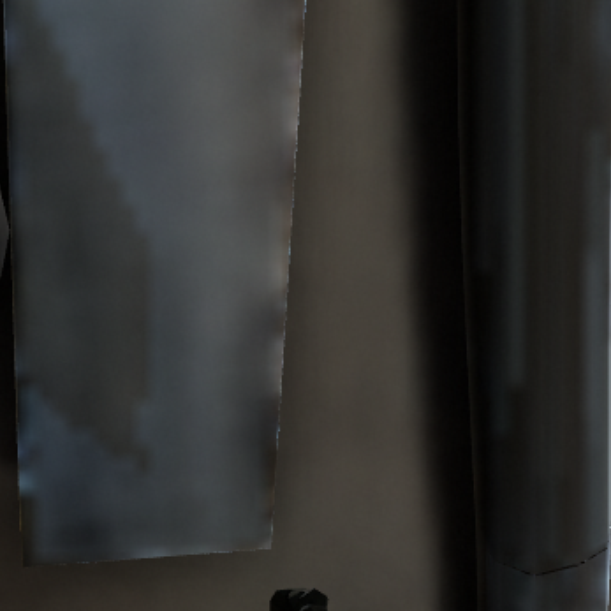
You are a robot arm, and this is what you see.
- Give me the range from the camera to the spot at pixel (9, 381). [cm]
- 11.3 centimetres
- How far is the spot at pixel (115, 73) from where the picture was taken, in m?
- 0.090 metres
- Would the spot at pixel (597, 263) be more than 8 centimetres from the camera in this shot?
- Yep
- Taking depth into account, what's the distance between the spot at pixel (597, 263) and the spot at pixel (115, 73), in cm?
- 3.2 centimetres
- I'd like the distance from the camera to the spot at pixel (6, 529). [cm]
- 12.0 centimetres
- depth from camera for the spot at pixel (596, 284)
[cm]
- 9.9 centimetres
